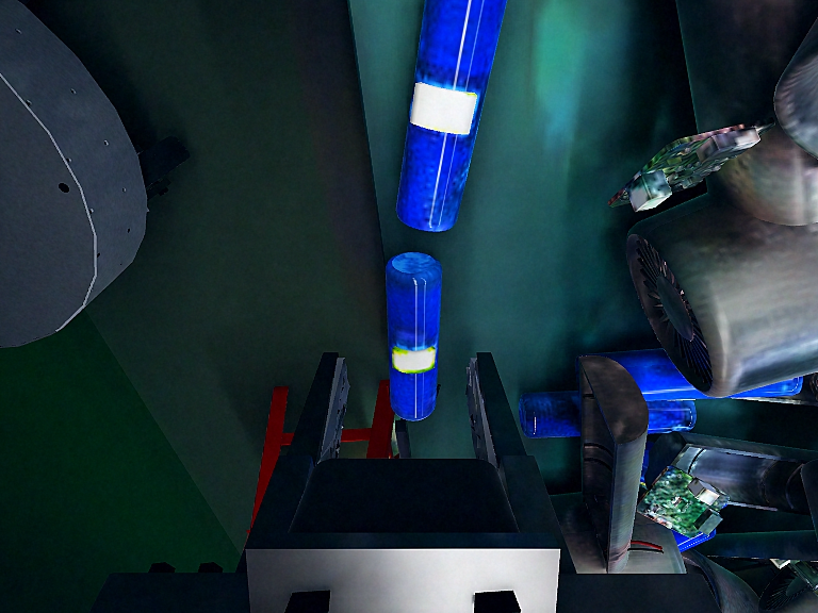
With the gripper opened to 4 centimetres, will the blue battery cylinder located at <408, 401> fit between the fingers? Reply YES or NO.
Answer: YES
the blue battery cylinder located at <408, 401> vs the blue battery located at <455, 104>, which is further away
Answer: The blue battery cylinder
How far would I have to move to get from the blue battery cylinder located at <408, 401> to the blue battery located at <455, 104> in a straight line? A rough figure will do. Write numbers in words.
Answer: Ten centimetres
